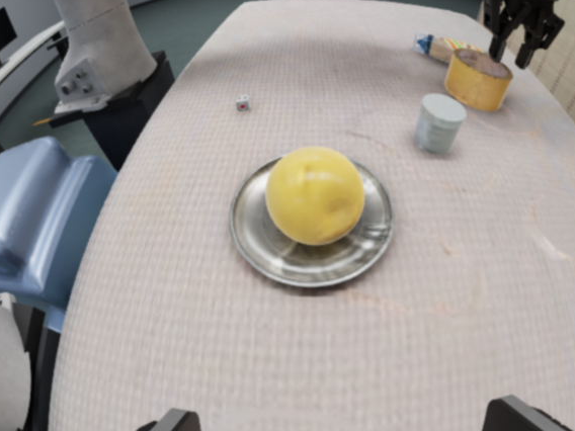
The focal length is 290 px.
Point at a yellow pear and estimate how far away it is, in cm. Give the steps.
Location: (316, 198)
Edges: (265, 195), (364, 195)
Apparent size = 364 − 265 = 99 px
Physical size ≈ 6.8 cm
Distance from the camera = focal length × physical size / apparent size = 290 × 6.8 / 99 = 19.9 cm
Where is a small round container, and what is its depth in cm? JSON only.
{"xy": [432, 140], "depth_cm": 27.9}
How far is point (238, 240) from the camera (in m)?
0.227
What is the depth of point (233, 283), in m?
0.221
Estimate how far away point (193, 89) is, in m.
0.378
